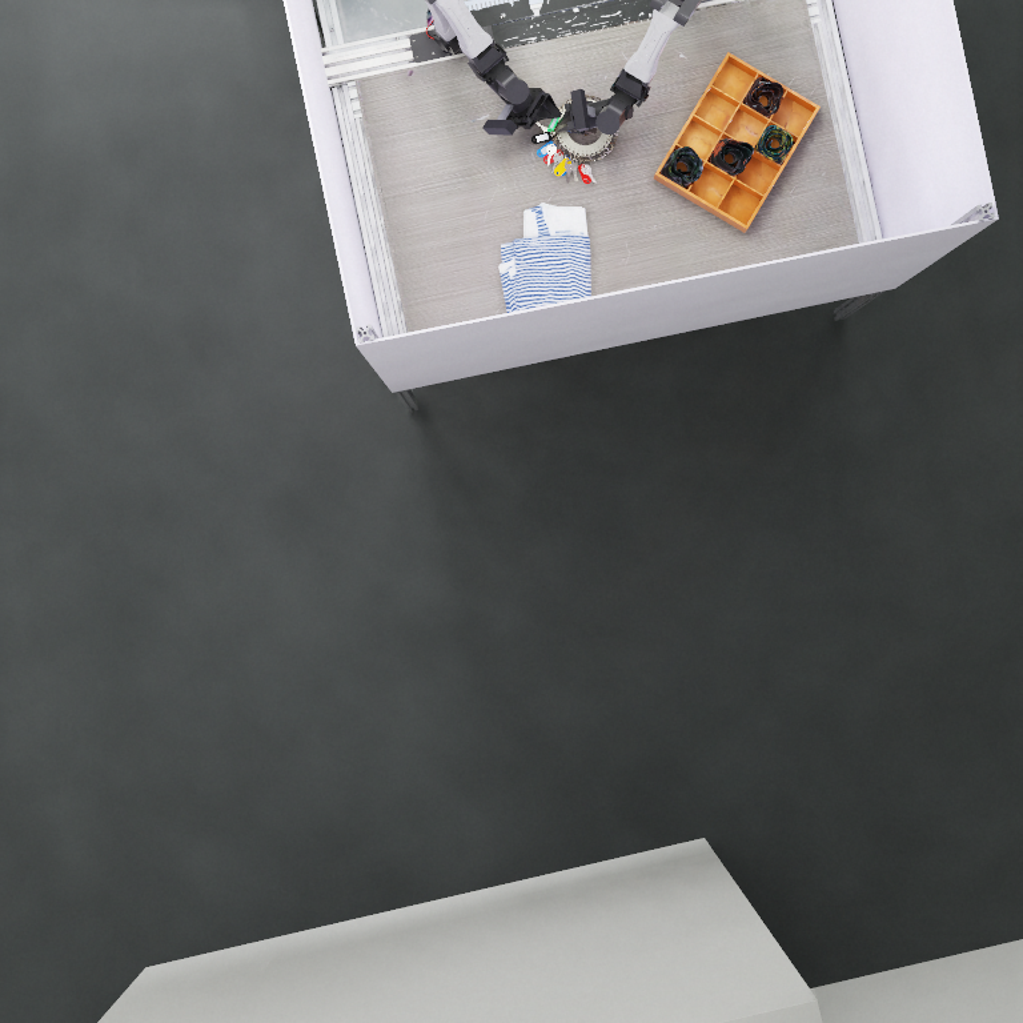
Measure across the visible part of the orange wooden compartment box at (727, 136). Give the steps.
True size: about 25.8 cm
Opposite edges: (690, 114), (782, 170)
Size in the image = sqrt((782 - 690)^2 + (170 - 114)^2) = 108 px
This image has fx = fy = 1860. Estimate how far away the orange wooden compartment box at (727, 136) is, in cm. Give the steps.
Depth = focal length * true size / size in the image = 1860 * 25.8 / 108 = 444.3 cm
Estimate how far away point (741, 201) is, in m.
4.480
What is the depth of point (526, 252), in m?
4.463
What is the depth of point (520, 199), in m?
4.484
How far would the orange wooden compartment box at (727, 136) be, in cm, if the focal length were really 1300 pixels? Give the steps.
Depth = focal length * true size / size in the image = 1300 * 25.8 / 108 = 310.6 cm
